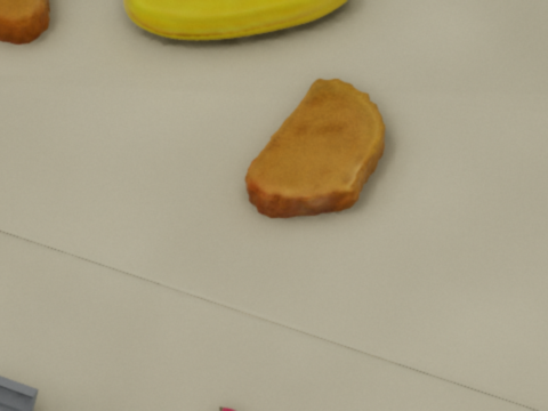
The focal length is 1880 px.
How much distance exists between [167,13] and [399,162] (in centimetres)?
22.3

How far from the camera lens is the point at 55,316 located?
4.305ft

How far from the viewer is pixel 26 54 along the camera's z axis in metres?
1.483

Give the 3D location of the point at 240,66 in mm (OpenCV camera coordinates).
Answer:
(-26, -108, 1458)

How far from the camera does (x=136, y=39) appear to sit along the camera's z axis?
1486 millimetres

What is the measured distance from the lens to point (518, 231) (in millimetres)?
1333

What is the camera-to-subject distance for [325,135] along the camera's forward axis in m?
1.375

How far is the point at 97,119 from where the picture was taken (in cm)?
143.2

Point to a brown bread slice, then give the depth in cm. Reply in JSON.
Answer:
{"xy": [335, 120], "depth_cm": 138.5}

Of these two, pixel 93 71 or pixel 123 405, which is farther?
pixel 93 71

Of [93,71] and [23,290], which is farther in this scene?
[93,71]

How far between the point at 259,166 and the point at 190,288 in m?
0.108

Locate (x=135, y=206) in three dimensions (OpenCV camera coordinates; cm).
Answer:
(-10.1, 0.0, 137.3)

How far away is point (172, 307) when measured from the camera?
131.0cm

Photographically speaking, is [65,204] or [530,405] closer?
[530,405]

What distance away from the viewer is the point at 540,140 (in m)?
1.387

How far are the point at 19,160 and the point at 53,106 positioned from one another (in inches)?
2.28

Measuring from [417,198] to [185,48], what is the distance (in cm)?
23.9
